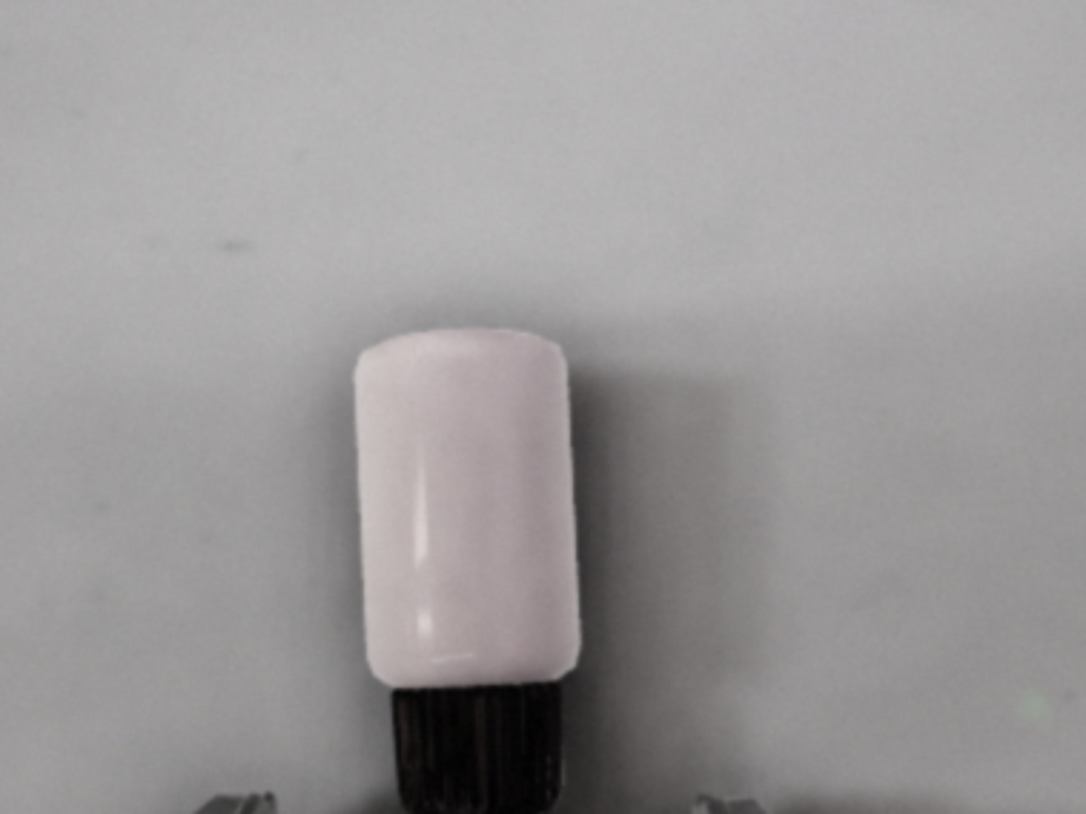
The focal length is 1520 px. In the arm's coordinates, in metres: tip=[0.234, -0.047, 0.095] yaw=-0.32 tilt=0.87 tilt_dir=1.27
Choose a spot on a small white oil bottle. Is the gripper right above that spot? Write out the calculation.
Small white oil bottle: at (502, 548)
Spot straight below the gripper: (481, 769)
Gap right in the image ≈ 0.002 m
Gap up in the image ≈ 0.020 m
Image right, in the arm's axes = (cos(yaw), sin(yaw)) = (cos(-0.32), sin(-0.32)) = (0.949, -0.315)
Image up, in the arm's axes = (-sin(yaw), cos(yaw)) = (0.315, 0.949)
Move = gap right × image right + gap up × image up = 0.002 × (0.949, -0.315) + 0.020 × (0.315, 0.949) = (0.008, 0.018) m
New position = tip + move = (0.234, -0.047) + (0.008, 0.018) = (0.242, -0.029) m
Length of the move = √(0.008² + 0.018²) = 0.01970 m
Lined up (within 0.02 m)? 0.01970 < 0.02, so yes
